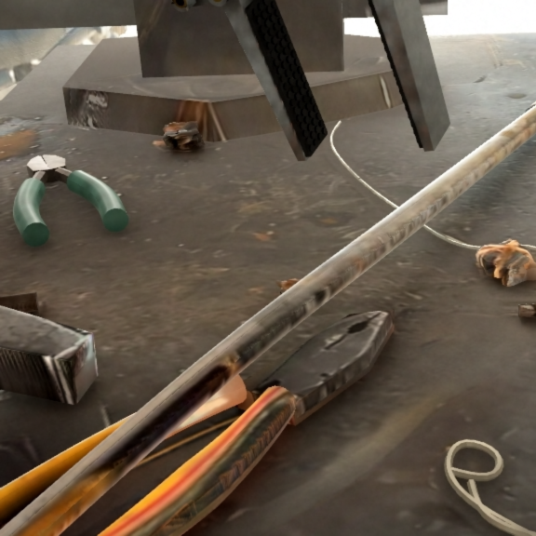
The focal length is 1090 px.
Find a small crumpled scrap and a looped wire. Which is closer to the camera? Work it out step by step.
Small crumpled scrap: at (177, 131), depth ≈ 67.9 cm
Looped wire: at (483, 509), depth ≈ 34.6 cm
Comparison: 34.6 < 67.9
Closer: looped wire
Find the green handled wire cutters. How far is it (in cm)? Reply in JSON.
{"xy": [45, 173], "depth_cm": 61.8}
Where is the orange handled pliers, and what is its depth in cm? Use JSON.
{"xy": [314, 381], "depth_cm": 40.6}
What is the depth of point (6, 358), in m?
0.414
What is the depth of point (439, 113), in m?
0.457
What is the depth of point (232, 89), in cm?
69.9
